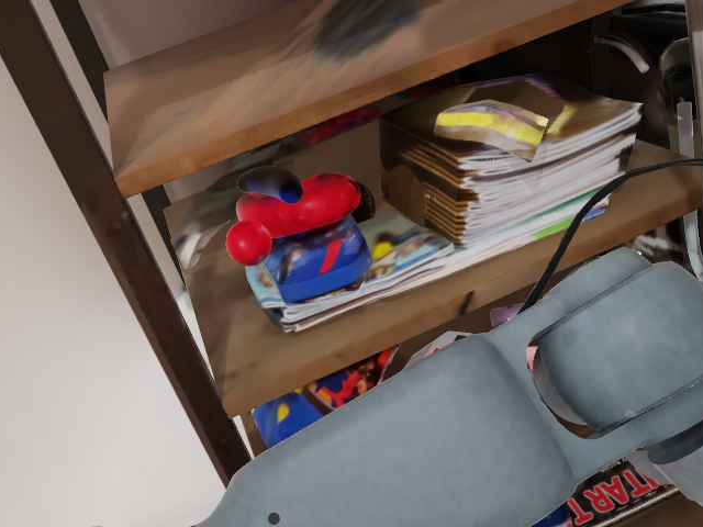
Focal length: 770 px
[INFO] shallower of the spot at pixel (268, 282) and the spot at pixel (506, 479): spot at pixel (506, 479)
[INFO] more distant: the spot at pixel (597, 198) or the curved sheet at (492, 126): curved sheet at (492, 126)
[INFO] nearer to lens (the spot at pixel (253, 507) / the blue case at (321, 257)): spot at pixel (253, 507)
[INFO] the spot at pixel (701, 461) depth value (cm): 37.3
